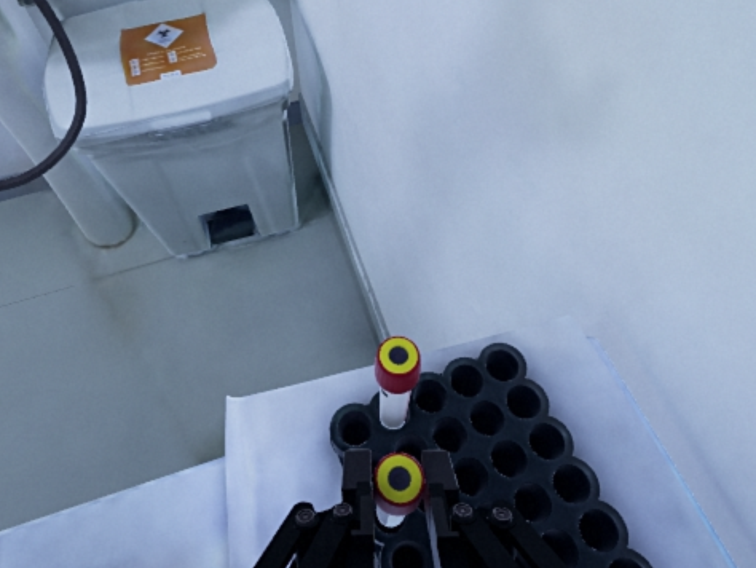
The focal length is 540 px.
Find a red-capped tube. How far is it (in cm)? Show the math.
Position in the image: (401, 355)
Endpoints: (397, 337), (397, 394)
Apparent size = 394 − 337 = 57 px
True size ≈ 2.1 cm
Distance from the camera = focal length × true size / apparent size = 540 × 2.1 / 57 = 19.9 cm
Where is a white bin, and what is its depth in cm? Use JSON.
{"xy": [219, 173], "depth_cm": 98.8}
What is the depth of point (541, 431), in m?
0.238
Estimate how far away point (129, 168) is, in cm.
91.6
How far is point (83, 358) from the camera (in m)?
1.119
